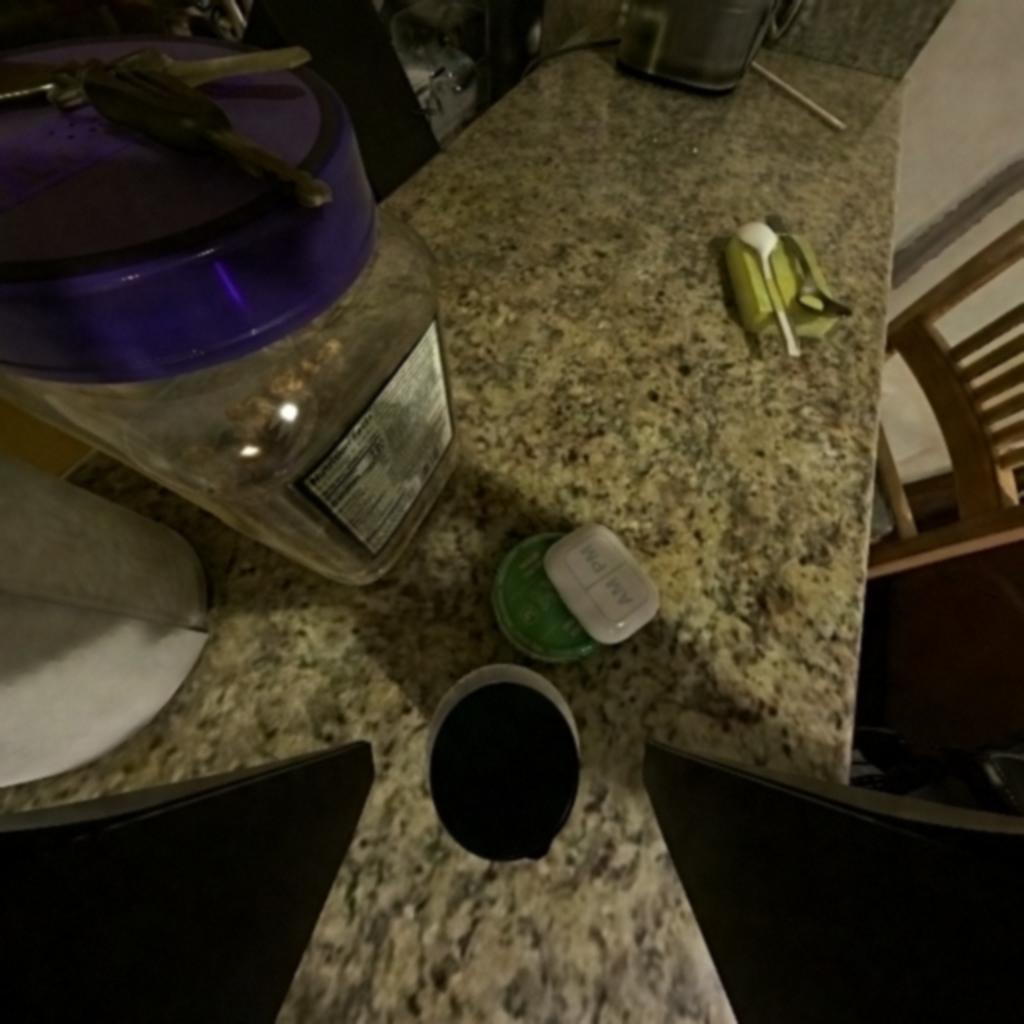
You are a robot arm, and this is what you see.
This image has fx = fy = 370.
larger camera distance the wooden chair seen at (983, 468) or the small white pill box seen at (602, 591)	wooden chair
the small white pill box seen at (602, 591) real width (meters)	0.058
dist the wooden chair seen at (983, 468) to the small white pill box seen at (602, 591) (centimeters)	81.1
